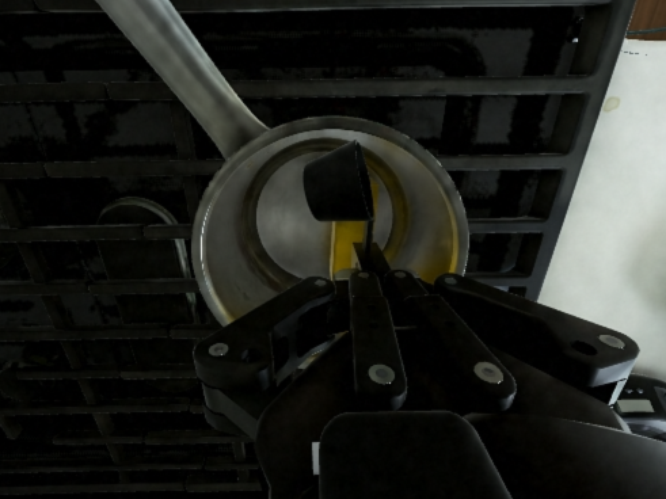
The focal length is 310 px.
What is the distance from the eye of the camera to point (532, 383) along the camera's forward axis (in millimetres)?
82

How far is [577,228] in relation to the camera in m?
0.310

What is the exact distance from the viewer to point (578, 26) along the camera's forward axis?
244 mm

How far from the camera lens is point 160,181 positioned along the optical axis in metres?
0.283

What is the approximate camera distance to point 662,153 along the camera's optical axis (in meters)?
0.287

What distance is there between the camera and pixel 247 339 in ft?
0.298

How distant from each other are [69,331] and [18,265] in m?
0.109

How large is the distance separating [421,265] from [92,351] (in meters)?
0.401

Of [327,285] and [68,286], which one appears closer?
[327,285]

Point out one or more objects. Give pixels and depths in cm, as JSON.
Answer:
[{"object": "black coffee scoop", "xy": [347, 183], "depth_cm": 12.5}]

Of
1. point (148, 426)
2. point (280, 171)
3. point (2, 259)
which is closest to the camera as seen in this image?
point (280, 171)

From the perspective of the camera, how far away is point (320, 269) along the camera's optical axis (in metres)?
0.264

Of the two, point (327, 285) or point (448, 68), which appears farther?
point (448, 68)

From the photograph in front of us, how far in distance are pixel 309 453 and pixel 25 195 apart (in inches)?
14.92

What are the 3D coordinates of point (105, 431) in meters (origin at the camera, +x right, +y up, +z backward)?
(-0.261, -0.208, -0.338)

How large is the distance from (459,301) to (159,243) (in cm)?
26.9

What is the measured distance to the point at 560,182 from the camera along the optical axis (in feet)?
0.824

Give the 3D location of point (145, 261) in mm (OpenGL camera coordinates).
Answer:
(-182, -11, -291)
